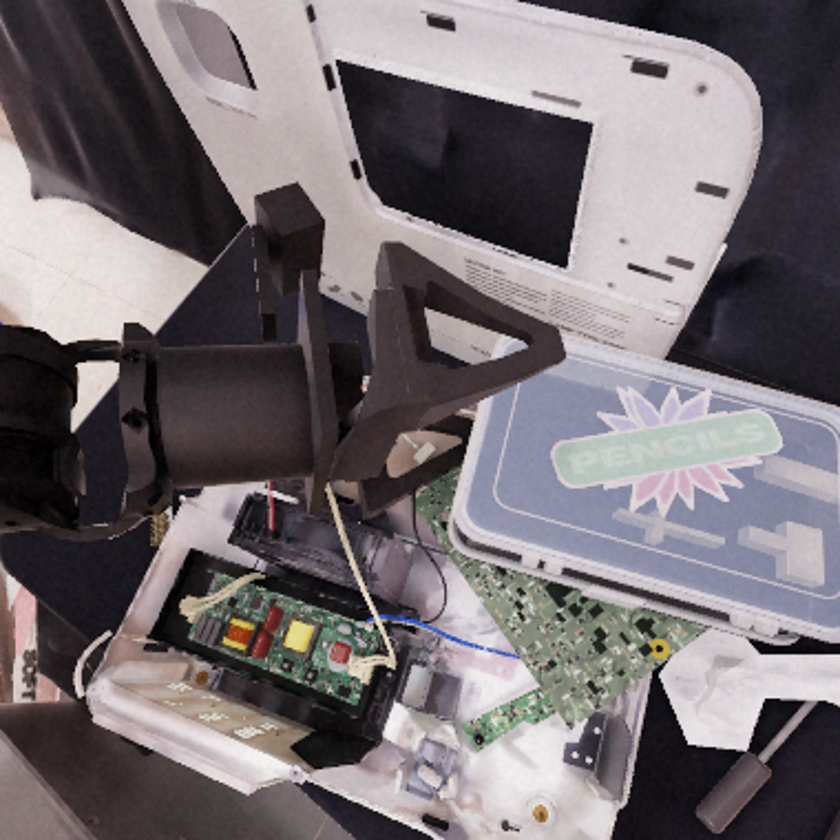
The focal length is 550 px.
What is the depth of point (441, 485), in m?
0.326
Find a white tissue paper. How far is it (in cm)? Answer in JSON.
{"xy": [726, 715], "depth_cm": 32.1}
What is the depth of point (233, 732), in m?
0.292
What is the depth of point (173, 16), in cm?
28.5
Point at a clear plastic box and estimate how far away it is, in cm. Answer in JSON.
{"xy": [695, 460], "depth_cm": 23.5}
